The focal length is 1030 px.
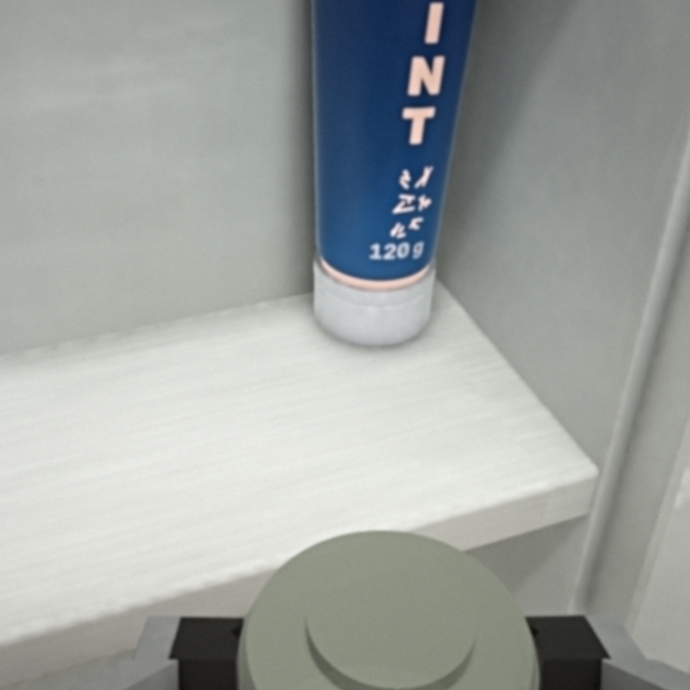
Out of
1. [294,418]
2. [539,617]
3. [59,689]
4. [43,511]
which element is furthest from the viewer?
[59,689]

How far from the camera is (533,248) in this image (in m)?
0.260

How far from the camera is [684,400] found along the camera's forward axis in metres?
0.226

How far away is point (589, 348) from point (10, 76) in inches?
5.92

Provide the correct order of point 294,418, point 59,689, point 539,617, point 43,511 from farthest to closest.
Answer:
point 59,689
point 294,418
point 43,511
point 539,617

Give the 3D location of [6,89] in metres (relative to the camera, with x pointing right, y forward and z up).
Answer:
(-0.080, 0.238, 0.060)

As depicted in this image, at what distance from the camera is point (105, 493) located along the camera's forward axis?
240 mm

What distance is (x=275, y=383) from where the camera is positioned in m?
0.274

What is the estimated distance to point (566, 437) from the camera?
0.262m

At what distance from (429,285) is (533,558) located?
8.4cm

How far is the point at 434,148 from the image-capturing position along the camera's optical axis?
0.833 feet

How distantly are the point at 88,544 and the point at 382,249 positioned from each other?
10.4 cm

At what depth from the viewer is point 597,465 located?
0.255 meters

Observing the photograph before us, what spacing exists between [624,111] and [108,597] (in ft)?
0.486

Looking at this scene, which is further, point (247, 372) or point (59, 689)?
point (59, 689)

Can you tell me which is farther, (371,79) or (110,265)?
(110,265)

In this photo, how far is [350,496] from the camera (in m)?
0.243

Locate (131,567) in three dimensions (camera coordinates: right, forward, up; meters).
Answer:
(-0.046, 0.224, -0.048)

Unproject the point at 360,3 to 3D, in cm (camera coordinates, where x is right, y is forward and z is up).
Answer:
(0.4, 23.5, 7.9)

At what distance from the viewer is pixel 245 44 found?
0.254 m

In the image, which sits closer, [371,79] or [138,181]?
[371,79]

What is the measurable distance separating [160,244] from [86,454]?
0.063 metres

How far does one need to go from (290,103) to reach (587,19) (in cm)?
8.3
